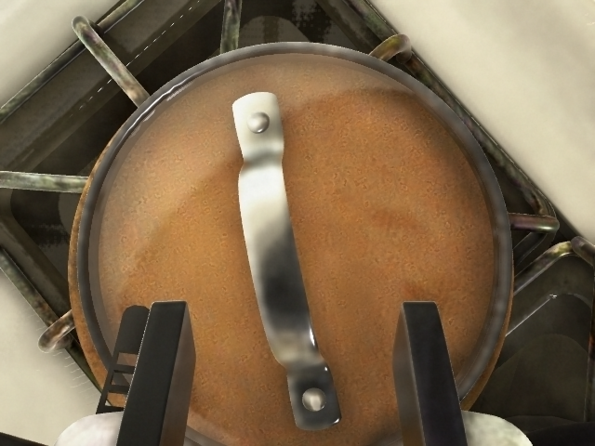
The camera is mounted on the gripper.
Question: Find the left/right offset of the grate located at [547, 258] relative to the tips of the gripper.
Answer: Should be 113 mm right.

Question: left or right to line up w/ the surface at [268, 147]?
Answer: Left, as far as I can tell.

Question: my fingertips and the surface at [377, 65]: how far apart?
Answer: 130 mm away.

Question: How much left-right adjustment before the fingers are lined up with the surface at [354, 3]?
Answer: Looks like 27 mm right.

